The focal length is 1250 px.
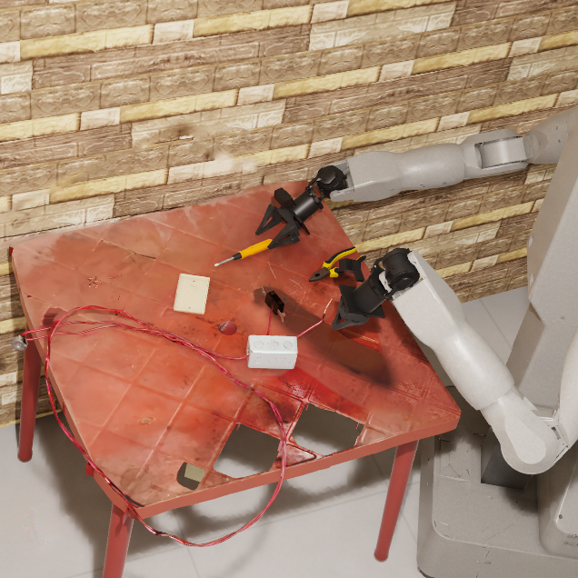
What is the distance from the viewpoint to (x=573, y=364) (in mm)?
2404

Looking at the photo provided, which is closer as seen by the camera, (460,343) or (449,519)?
(460,343)

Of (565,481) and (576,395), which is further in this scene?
(565,481)

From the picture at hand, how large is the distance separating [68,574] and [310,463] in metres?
0.906

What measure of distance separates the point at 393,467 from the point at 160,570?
2.266 ft

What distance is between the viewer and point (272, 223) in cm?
303.8

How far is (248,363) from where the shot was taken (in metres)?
2.757

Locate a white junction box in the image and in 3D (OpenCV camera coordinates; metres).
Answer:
(278, 350), at (-0.023, 0.135, 2.735)

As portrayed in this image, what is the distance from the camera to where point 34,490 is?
333.9 cm

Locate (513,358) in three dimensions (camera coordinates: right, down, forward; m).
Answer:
(0.545, 0.168, 3.021)

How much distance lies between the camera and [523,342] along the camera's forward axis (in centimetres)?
294.2

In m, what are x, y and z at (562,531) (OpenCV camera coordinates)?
(0.668, 0.592, 3.049)

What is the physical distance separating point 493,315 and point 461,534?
41.49 inches

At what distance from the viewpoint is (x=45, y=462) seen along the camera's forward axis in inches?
134.01

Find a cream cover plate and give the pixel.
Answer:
(183,293)

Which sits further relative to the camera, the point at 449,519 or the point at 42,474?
the point at 42,474

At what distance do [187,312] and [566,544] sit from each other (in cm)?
110.9

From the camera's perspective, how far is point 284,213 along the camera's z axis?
2987mm

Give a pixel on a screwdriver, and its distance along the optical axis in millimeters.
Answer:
[259,247], 3003 millimeters

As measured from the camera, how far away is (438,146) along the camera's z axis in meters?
3.015
